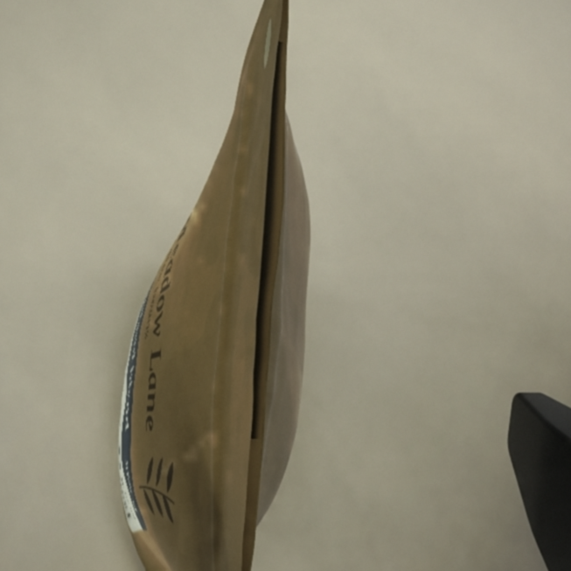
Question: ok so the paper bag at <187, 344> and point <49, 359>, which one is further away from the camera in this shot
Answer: That's point <49, 359>.

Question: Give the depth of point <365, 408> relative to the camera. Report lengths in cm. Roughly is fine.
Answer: Roughly 28 centimetres from the viewpoint.

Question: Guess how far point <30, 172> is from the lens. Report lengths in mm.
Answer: 275 millimetres, roughly.

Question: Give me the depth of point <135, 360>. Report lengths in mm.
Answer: It's about 207 millimetres away.

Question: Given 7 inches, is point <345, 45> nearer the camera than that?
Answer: no

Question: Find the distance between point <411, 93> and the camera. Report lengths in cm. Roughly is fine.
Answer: That's 33 centimetres.

